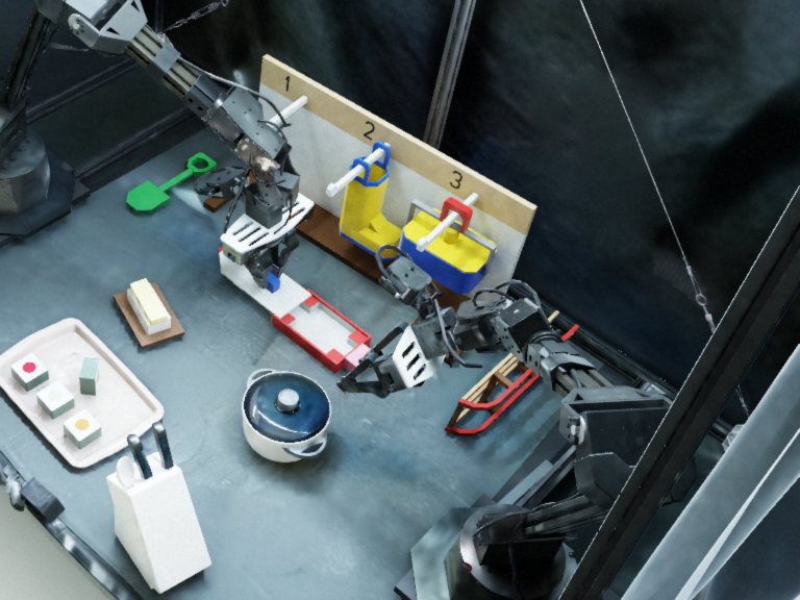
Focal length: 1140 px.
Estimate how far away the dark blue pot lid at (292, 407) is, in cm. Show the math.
Actual span ≈ 11.3 cm
Opposite edges: (243, 407), (330, 407)
Span in pixels = 330 − 243 = 87 px
Depth = focal length × actual span / span in pixels = 1140 × 11.3 / 87 = 148.1 cm
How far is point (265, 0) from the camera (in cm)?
178.6
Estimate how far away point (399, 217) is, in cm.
169.6
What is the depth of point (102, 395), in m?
1.535
